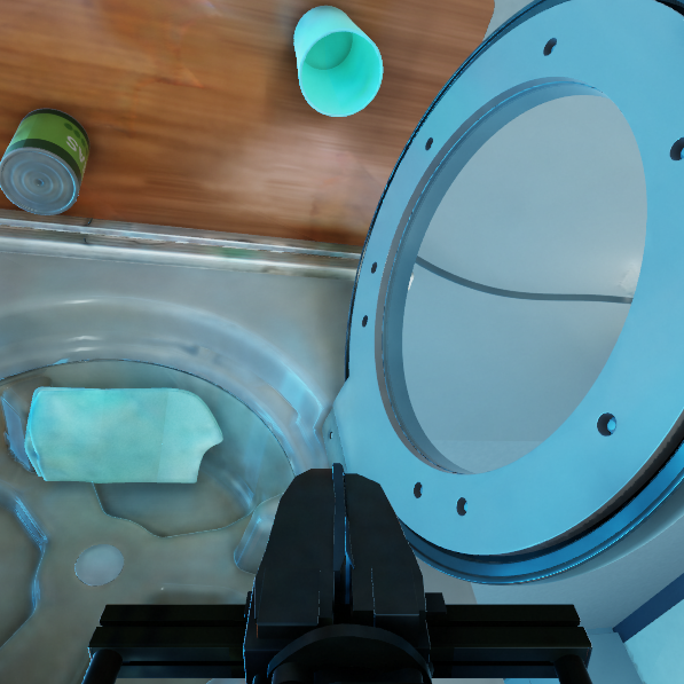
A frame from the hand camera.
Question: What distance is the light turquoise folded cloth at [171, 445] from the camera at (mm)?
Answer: 418 millimetres

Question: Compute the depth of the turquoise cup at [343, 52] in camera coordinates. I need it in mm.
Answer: 392 millimetres

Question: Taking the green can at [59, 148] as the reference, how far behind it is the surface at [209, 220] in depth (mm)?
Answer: 107 millimetres

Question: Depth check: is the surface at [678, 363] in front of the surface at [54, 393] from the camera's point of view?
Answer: yes

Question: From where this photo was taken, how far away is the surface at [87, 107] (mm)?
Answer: 390 millimetres

